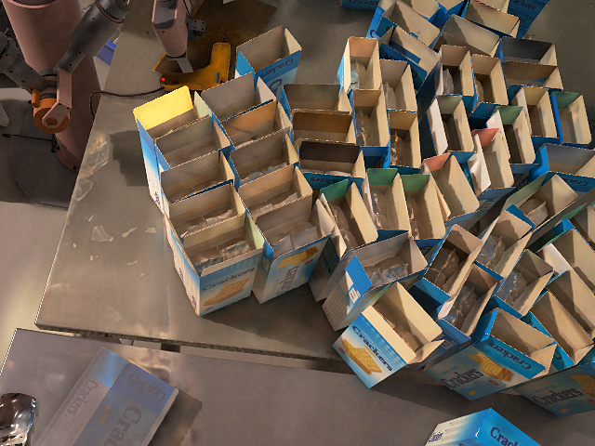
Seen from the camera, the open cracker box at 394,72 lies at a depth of 122.2 centimeters.
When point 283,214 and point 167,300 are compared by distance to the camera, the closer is point 283,214.
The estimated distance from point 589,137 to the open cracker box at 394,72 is 38.8 centimeters.
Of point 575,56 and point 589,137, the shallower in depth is point 589,137.
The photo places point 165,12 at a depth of 121.3 centimeters.
